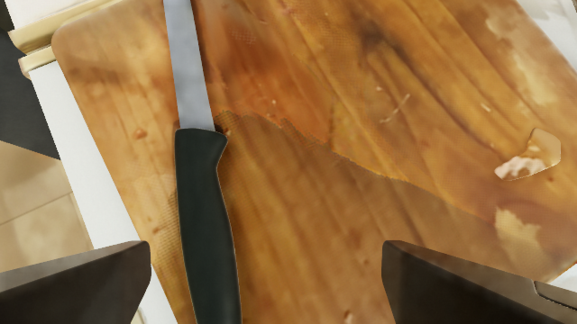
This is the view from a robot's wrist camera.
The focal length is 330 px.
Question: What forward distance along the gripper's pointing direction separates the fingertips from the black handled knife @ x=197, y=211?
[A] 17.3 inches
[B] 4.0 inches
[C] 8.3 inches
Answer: [B]

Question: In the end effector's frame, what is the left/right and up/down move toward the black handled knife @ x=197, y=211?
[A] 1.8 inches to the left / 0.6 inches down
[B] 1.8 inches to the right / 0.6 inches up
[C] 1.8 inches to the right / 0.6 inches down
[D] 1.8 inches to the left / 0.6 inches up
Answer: [A]

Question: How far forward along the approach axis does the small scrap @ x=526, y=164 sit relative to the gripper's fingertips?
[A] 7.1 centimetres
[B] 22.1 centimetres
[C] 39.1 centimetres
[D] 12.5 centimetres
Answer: [D]

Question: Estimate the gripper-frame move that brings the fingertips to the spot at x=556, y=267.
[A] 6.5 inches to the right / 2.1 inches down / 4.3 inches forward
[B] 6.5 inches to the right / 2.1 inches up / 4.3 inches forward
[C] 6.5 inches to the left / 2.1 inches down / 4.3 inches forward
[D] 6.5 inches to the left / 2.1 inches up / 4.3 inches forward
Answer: [A]

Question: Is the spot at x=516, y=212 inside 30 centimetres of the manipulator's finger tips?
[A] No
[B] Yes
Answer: [B]

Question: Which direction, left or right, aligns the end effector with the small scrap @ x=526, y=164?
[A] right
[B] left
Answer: [A]

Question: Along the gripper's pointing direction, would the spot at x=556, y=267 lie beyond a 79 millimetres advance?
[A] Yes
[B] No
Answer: [A]

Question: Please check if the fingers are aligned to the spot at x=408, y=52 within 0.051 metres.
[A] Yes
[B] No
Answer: [B]

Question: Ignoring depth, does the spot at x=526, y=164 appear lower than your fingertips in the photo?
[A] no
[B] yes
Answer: [A]

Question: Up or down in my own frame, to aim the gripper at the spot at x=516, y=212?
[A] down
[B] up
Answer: [A]

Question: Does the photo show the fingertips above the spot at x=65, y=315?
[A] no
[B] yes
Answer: [B]

